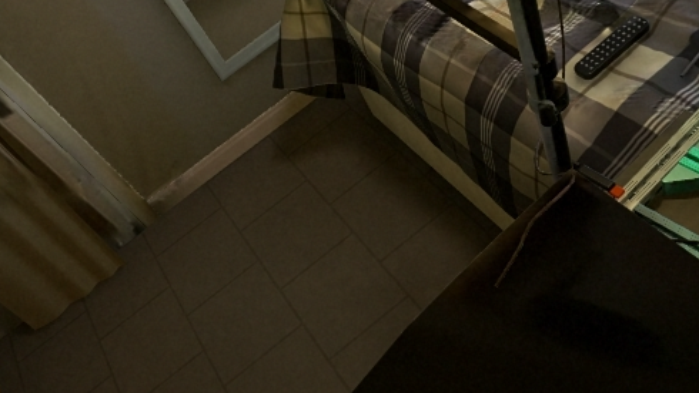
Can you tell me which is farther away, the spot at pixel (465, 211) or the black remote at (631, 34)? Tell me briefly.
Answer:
The spot at pixel (465, 211) sits farther back.
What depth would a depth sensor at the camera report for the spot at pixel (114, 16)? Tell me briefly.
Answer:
7.3 ft, roughly.
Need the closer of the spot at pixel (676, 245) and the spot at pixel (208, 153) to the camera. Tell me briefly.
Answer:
The spot at pixel (676, 245) is in front.
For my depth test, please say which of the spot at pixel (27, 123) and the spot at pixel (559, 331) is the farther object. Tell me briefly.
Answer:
That would be the spot at pixel (27, 123).
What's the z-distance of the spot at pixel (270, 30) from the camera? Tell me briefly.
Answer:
Estimated at 8.3 ft.
